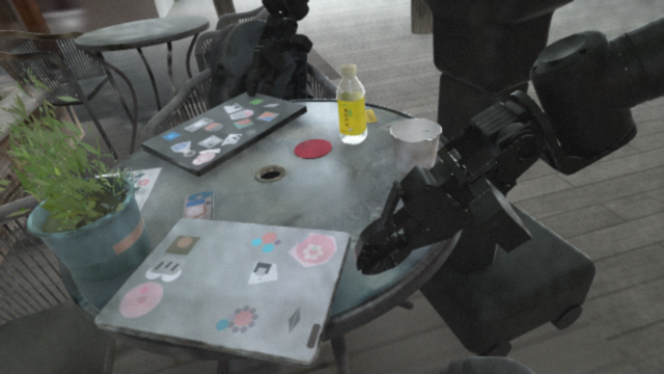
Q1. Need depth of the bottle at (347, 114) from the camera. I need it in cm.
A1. 81.2cm

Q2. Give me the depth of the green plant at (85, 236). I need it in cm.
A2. 52.7cm

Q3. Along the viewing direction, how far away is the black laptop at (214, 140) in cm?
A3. 88.7cm

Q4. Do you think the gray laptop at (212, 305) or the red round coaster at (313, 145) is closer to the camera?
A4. The gray laptop

